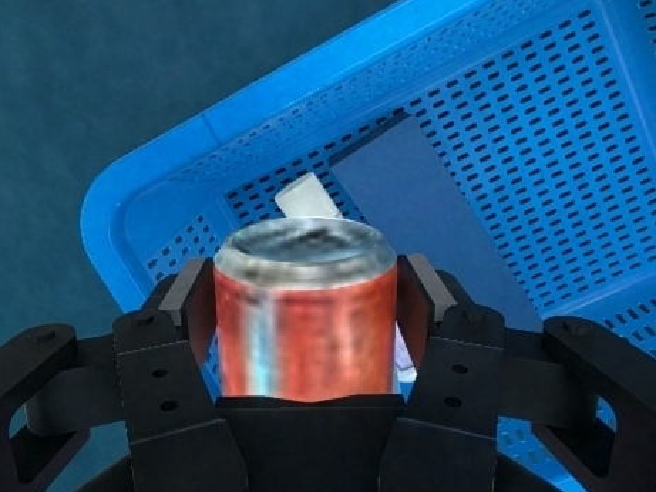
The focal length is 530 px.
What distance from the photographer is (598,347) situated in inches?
3.99

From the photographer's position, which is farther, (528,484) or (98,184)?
(98,184)

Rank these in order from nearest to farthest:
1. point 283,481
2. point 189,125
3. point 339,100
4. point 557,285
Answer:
point 283,481, point 189,125, point 339,100, point 557,285

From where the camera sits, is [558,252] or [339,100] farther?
[558,252]

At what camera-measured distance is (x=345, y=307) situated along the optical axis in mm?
139

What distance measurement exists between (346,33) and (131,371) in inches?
7.18

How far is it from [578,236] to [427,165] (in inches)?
5.11

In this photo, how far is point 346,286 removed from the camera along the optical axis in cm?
13.8

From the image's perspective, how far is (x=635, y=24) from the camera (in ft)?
1.018

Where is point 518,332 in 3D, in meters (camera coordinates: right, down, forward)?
(0.041, 0.018, 0.117)

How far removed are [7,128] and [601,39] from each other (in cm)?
37.5

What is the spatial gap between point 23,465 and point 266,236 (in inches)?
3.75

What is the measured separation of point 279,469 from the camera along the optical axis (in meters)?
0.072

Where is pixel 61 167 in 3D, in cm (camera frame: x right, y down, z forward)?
(-17.8, -5.3, 34.2)

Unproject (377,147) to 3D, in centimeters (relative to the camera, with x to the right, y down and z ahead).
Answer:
(2.8, -5.6, 30.1)

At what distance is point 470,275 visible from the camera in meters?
0.326

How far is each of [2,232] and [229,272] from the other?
29.0 centimetres

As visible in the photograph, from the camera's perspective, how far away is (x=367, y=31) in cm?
22.2

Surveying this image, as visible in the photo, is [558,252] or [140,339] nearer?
[140,339]

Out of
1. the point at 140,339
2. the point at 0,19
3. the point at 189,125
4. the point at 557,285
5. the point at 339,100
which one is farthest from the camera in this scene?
the point at 557,285

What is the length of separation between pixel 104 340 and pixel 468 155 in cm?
27.7

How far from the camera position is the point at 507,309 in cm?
33.3

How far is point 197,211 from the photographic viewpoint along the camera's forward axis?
0.328 metres
